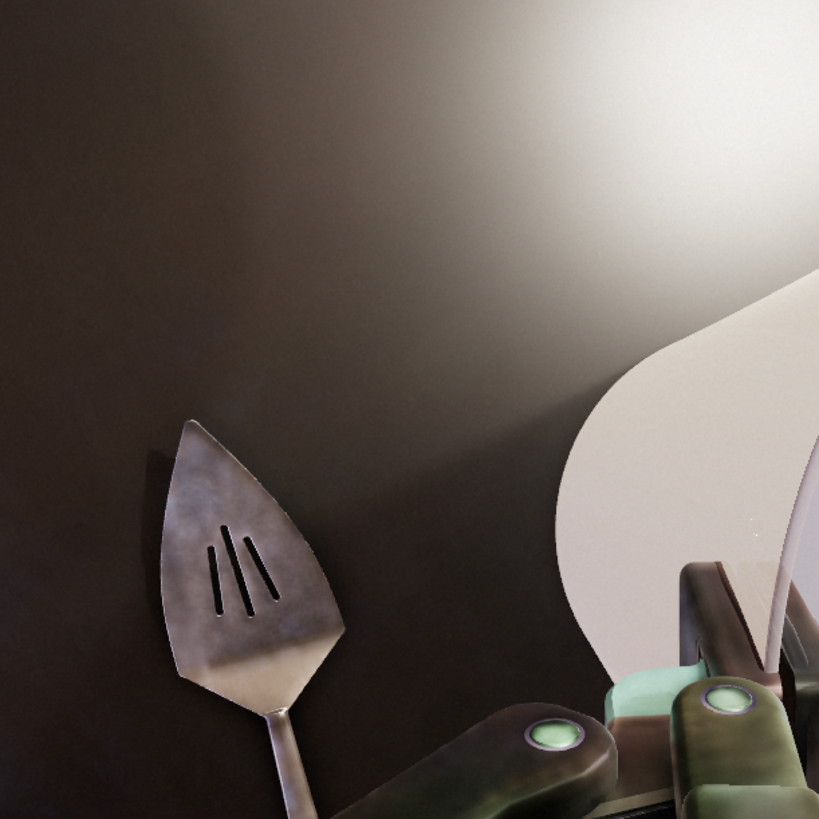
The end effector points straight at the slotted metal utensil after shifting 13.1 cm left and 13.4 cm down.
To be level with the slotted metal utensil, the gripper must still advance 26.1 cm.
